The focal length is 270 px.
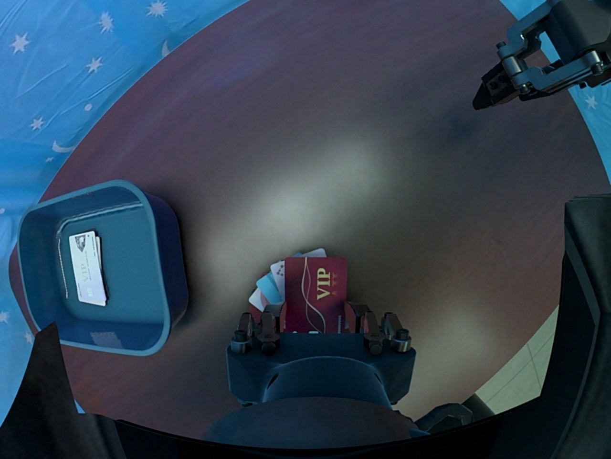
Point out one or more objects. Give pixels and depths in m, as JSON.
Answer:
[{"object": "cyan card", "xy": [272, 297], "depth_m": 0.258}, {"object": "white card", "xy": [89, 281], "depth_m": 0.257}, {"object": "blue storage box", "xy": [132, 300], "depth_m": 0.264}]

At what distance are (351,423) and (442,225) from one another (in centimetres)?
26.7

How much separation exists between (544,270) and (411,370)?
31.5 cm

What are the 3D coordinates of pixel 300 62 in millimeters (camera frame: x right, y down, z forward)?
(-6, -185, 260)

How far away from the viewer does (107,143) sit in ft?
0.87

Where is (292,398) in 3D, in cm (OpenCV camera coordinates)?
(-0.3, 3.4, 4.7)

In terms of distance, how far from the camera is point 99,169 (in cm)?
26.7

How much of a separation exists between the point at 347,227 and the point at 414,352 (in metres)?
0.16

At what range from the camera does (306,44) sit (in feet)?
0.85

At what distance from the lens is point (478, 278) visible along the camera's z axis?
0.27m

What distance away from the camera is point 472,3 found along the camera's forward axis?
0.25 m

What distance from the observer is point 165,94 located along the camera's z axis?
263 mm

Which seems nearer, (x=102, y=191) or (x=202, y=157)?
(x=102, y=191)

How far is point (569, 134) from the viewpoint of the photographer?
0.26 m

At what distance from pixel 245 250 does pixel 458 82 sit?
0.32 m

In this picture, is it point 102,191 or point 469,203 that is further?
point 469,203

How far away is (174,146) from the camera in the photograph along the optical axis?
26.5 centimetres

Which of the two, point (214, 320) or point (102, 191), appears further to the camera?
point (214, 320)
